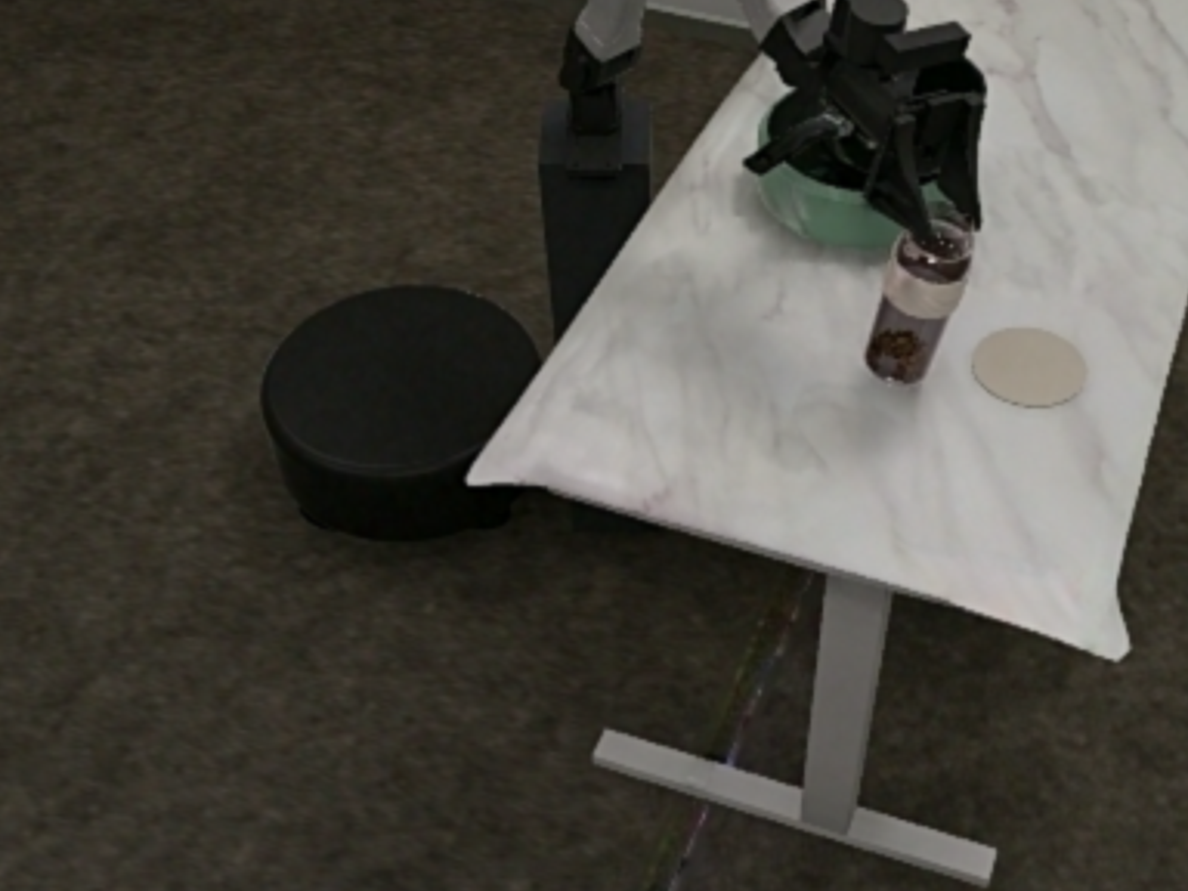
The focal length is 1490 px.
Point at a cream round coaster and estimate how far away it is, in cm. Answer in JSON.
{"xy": [1047, 378], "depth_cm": 162.2}
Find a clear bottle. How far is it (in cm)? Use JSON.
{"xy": [932, 295], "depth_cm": 147.7}
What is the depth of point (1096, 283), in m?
1.728
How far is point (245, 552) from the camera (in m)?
2.397
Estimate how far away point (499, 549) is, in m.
2.404
